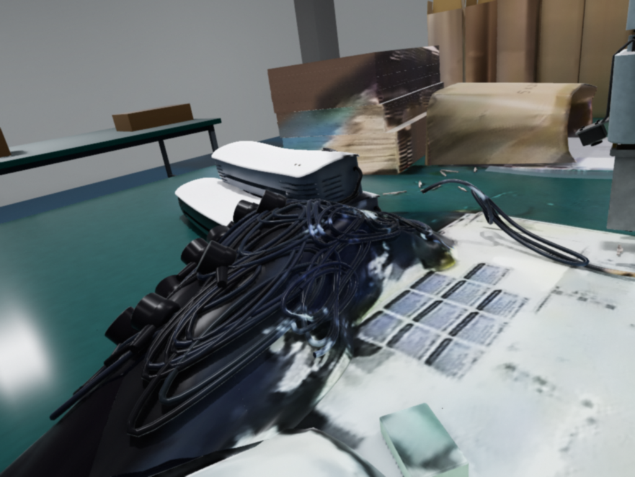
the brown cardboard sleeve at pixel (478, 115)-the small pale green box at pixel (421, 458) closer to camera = The small pale green box
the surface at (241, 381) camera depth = 34.7 centimetres
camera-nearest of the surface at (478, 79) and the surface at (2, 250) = The surface at (2, 250)
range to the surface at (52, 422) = 38.3 centimetres
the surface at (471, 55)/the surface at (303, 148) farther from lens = The surface at (471, 55)
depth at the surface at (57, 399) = 41.2 centimetres
